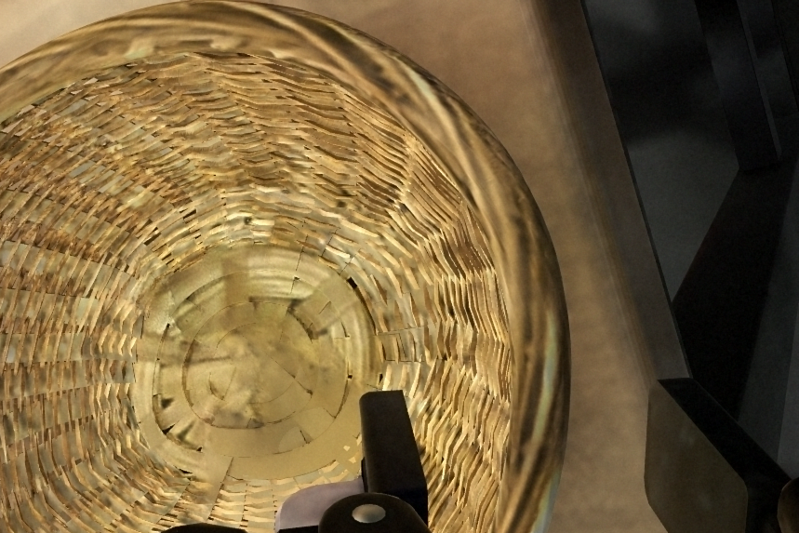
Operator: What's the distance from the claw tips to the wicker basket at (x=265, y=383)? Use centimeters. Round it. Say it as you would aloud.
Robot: Twelve centimetres.
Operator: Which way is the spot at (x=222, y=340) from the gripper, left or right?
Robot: Left.
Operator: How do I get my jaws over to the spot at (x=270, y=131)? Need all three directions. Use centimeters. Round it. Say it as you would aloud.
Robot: Four centimetres to the left, four centimetres up and eight centimetres forward.
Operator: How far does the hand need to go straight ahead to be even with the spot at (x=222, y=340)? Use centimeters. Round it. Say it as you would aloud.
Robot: Eleven centimetres.
